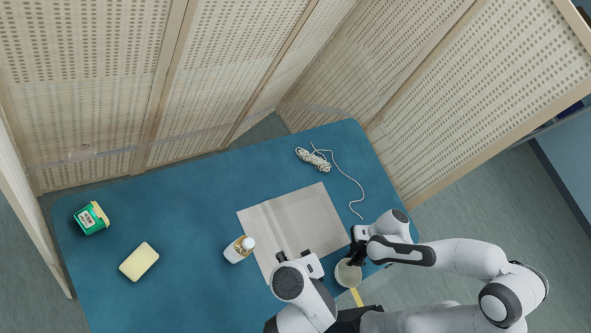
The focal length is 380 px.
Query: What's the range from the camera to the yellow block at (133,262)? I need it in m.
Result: about 1.2 meters
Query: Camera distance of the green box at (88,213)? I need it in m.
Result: about 1.2 meters
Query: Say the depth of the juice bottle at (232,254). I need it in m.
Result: about 1.3 meters
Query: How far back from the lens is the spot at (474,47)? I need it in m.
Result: about 1.4 meters
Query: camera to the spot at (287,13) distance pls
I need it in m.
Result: about 1.4 meters
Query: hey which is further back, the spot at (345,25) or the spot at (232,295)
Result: the spot at (345,25)
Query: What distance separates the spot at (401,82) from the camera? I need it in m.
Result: about 1.8 meters
